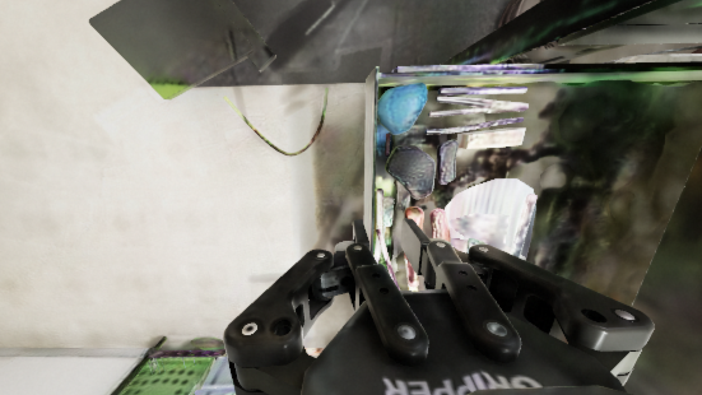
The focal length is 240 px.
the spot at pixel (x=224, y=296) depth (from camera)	43 inches.
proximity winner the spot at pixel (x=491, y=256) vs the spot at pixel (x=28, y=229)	The spot at pixel (x=491, y=256).
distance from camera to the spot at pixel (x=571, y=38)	9 inches.
